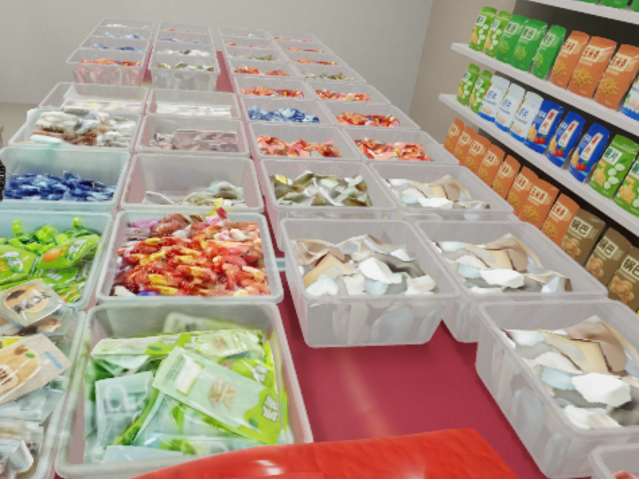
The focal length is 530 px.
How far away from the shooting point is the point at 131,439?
24.46 inches

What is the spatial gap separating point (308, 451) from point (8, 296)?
45.2 centimetres

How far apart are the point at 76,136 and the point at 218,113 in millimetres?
530

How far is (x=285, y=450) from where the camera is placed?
541mm

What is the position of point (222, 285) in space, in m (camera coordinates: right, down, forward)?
(-0.162, 0.078, 0.872)

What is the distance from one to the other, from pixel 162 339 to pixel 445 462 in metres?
0.423

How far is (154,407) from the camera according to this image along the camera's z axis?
651 mm

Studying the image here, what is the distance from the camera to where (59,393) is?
60.2 centimetres

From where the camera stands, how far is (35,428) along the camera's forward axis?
54.8 centimetres

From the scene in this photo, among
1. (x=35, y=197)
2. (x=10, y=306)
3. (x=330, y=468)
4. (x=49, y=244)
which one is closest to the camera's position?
(x=330, y=468)

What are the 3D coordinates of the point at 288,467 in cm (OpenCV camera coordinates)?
(-3.1, 22.8, 51.7)

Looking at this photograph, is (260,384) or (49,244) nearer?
(260,384)

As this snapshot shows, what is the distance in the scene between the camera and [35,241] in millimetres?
959

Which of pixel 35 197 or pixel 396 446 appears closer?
pixel 396 446

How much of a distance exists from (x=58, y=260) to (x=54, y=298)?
207mm

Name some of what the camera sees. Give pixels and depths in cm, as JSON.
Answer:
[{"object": "heaped red candy", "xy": [187, 285], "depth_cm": 84.6}]

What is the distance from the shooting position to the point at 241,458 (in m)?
0.521

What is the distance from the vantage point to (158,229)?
101.6 cm
